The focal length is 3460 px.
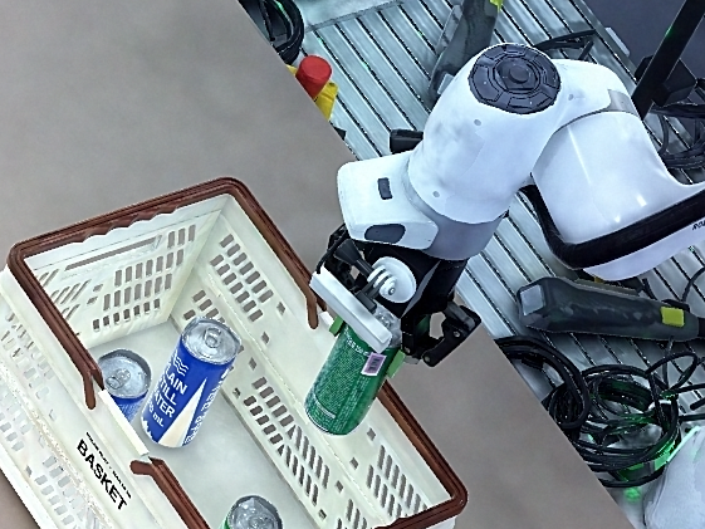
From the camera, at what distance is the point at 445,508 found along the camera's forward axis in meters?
2.927

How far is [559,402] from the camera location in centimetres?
348.8

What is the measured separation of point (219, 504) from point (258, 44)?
0.585m

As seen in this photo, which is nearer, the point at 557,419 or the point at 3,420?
the point at 3,420

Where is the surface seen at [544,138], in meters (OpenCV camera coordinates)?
(0.147, -0.096, 2.649)

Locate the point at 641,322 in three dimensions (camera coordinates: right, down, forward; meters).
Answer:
(0.298, 0.060, 3.567)

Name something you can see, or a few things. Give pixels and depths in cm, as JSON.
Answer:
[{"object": "black cables", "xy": [584, 398], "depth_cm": 345.3}]

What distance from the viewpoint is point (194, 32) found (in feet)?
11.397

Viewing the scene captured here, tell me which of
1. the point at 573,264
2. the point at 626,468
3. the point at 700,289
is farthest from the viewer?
the point at 700,289

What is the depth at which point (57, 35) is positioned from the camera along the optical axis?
340.6 centimetres

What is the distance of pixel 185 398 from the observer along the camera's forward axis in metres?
3.068

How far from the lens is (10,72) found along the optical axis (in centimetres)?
335.4

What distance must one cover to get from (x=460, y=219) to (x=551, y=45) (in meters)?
1.142

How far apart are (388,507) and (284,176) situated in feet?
1.576

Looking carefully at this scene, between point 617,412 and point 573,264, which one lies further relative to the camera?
point 617,412

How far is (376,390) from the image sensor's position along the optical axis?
2.902 meters

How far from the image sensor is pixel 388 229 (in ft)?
8.883

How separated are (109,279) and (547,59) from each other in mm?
589
